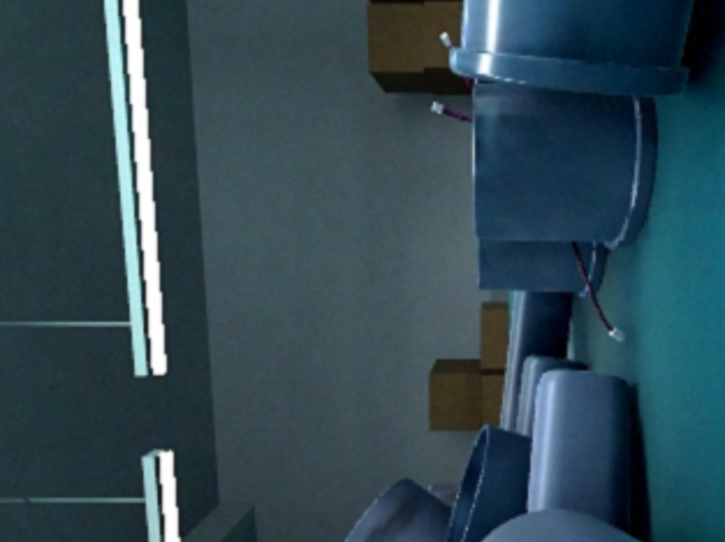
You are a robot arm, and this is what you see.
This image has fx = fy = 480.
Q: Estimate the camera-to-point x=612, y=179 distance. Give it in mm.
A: 133
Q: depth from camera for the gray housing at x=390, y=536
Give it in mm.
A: 203
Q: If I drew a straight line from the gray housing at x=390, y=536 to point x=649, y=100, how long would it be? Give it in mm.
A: 195
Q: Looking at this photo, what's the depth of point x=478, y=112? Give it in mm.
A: 146
